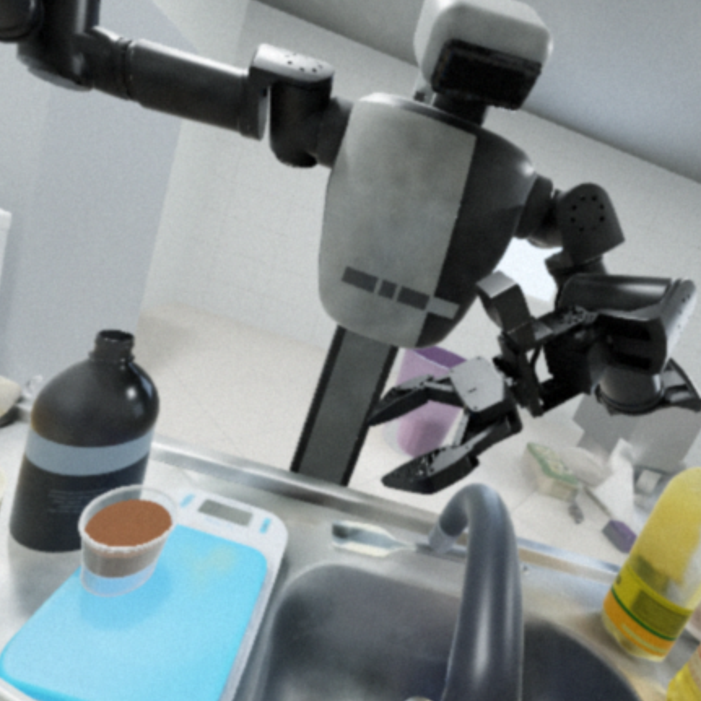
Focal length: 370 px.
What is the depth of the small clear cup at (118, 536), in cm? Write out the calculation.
Physical size: about 6.4 cm
Opposite edges: (79, 517), (159, 557)
Size in pixels = sqrt((159 - 79)^2 + (557 - 517)^2) = 89 px
Distance from the camera = focal length * physical size / size in pixels = 370 * 6.4 / 89 = 26.6 cm
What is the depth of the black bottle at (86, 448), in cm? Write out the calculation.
Physical size: about 19.1 cm
Opposite edges: (64, 552), (112, 330)
Size in pixels = sqrt((112 - 64)^2 + (552 - 330)^2) = 227 px
Distance from the camera = focal length * physical size / size in pixels = 370 * 19.1 / 227 = 31.1 cm
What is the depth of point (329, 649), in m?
0.410
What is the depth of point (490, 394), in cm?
37.7
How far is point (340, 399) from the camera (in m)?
0.830
